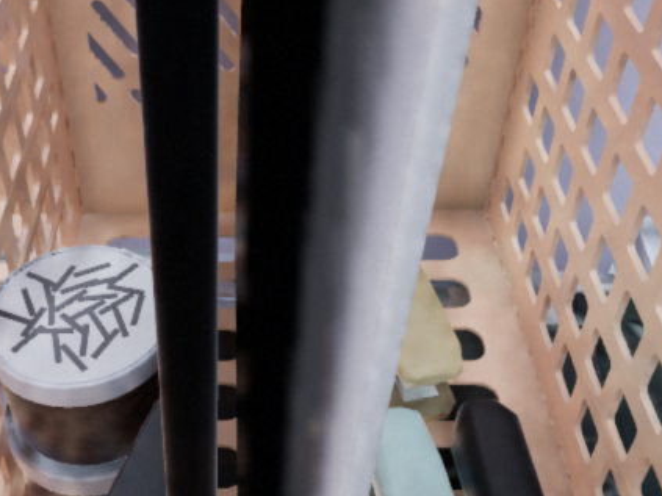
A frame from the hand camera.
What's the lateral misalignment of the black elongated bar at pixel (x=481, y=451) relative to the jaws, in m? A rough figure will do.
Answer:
Right by 0.07 metres.
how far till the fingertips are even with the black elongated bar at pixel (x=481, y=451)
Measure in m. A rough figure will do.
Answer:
Roughly 0.07 metres.
